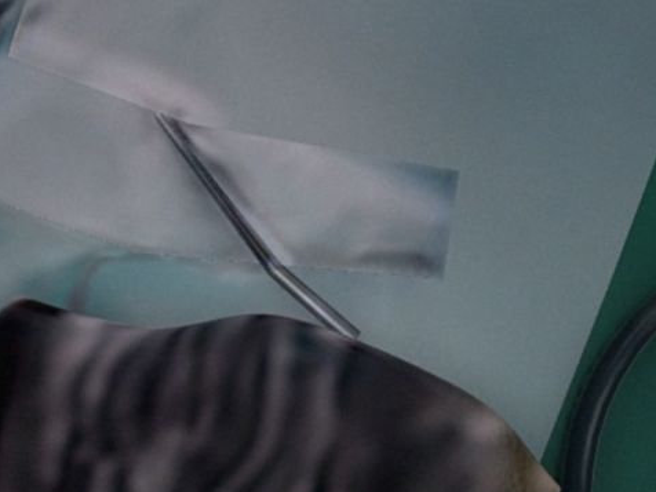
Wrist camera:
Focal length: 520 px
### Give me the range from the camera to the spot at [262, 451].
9.1 centimetres

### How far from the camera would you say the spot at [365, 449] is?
9.0 centimetres

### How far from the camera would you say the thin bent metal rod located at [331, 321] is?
12.2 centimetres

